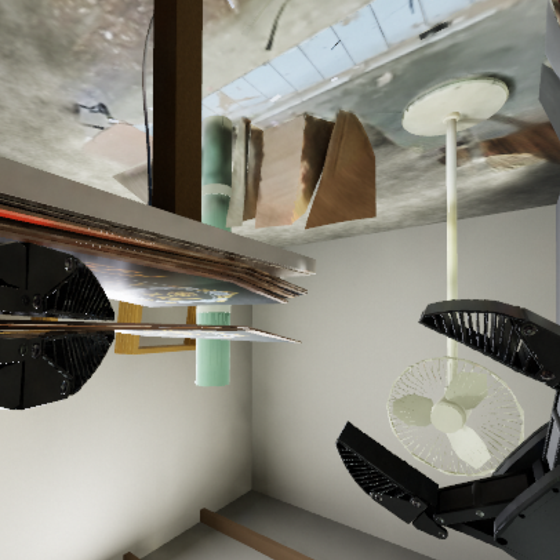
How far is the spot at column 544, row 466 located from the spot at column 551, row 505? (Unit: cm) Reply in plain English. Answer: About 3.3 cm apart.
From where this photo was taken, how far away is the spot at column 355, row 446? (Unit: cm) Reply in plain English. Answer: Somewhere near 25.2 cm.
Compute the depth of the spot at column 184, row 137 in camera coordinates. (Unit: cm) Reply in plain English. Answer: Depth: 47.3 cm.
